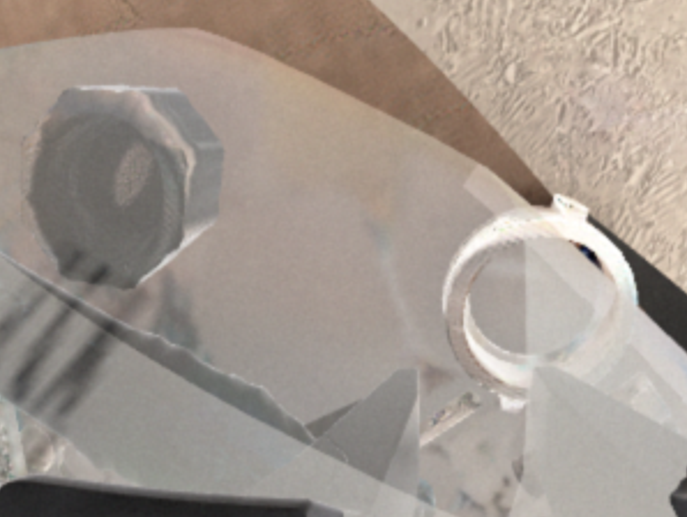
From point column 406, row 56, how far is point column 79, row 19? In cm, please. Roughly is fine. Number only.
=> 9
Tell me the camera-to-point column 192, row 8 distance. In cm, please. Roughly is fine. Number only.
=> 14
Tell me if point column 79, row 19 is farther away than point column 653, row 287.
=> No.
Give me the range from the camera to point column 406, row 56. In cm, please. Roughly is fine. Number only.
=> 14
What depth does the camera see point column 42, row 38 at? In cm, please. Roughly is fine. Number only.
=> 15
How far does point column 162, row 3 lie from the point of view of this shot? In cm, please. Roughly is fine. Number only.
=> 14
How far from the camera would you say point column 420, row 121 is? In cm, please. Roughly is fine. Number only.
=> 14
